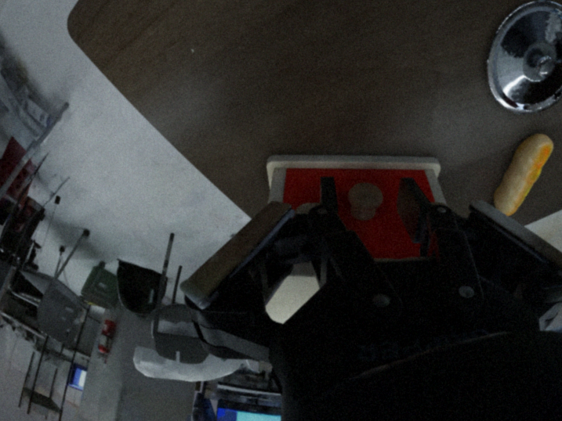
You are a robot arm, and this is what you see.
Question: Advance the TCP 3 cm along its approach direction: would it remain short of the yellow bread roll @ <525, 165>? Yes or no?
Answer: yes

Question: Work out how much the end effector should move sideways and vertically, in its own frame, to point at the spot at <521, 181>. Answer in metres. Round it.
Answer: right by 0.16 m, down by 0.02 m

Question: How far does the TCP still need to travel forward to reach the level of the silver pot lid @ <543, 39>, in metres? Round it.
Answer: 0.03 m

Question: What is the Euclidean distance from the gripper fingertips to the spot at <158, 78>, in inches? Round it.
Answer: 7 in

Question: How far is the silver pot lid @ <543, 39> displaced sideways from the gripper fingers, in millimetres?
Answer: right by 137 mm

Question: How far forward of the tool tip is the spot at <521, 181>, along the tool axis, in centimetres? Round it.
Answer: 6 cm

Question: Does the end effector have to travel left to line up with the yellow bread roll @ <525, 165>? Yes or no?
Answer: no

